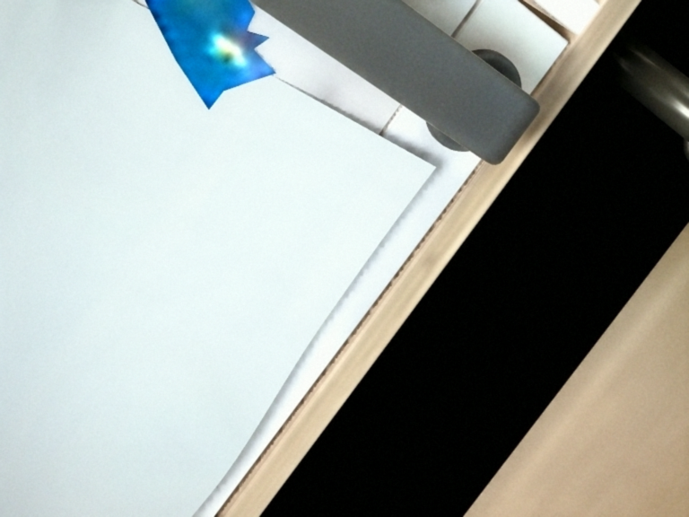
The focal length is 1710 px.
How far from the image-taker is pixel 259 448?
1.553 feet

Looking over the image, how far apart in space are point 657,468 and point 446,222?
1.098 feet

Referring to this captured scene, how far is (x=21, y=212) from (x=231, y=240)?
0.06 metres

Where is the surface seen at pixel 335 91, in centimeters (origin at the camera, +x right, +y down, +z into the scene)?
(-0.2, -4.2, 42.7)

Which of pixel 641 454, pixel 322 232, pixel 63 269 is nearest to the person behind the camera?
pixel 63 269

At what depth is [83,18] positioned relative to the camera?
38.2cm

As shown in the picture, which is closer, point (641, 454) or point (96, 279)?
point (96, 279)

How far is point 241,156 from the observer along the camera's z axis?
421 mm

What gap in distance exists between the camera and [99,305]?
423mm

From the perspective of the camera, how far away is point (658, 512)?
754 millimetres

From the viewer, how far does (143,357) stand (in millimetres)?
436

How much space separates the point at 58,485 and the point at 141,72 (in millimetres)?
115

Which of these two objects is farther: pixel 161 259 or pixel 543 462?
pixel 543 462

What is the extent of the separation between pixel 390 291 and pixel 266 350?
0.134 feet

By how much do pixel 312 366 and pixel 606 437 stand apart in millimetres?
350

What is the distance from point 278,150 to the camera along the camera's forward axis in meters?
0.42

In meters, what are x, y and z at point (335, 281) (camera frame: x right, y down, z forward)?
(-0.002, 0.006, 0.451)

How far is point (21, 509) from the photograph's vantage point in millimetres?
442

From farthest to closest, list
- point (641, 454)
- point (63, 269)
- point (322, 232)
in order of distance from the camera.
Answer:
1. point (641, 454)
2. point (322, 232)
3. point (63, 269)

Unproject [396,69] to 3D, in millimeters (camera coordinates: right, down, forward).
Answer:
(12, -44, 395)

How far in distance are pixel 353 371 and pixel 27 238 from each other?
4.41 inches

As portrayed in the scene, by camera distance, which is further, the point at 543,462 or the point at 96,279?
the point at 543,462

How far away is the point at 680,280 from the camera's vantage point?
2.605 ft
